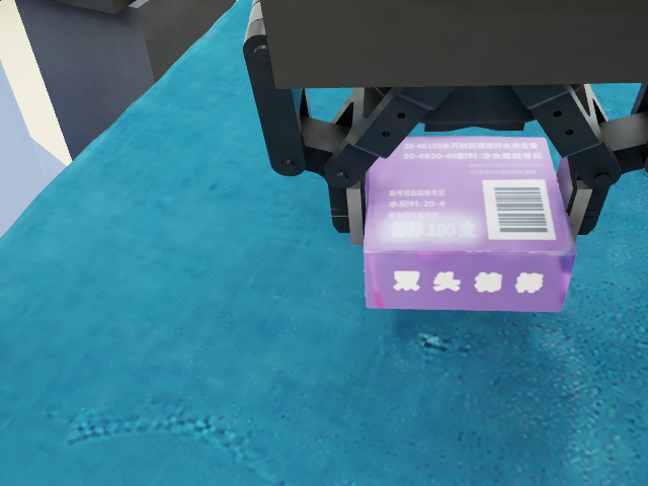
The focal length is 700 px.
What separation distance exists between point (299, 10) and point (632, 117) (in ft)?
0.531

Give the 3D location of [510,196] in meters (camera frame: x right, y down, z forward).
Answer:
(0.069, -0.017, 0.259)

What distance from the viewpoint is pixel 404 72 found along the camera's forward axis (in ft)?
0.400

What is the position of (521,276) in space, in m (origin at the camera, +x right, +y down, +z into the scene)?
(0.069, 0.012, 0.245)

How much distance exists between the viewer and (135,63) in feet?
1.984

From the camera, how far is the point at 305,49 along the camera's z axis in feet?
0.392

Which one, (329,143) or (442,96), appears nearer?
(442,96)

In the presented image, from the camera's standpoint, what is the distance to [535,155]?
0.906 ft

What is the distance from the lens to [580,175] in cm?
23.4

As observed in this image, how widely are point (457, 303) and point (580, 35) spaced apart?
0.154 meters

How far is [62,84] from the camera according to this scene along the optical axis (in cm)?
66.8

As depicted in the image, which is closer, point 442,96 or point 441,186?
point 442,96

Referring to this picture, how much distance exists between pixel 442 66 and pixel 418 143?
0.552 feet

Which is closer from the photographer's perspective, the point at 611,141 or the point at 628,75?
the point at 628,75

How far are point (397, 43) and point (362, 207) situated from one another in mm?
141

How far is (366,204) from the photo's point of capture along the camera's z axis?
0.845 ft

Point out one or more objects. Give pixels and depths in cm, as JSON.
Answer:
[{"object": "purple box", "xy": [442, 190], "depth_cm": 26.4}]

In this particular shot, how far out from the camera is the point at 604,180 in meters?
0.233
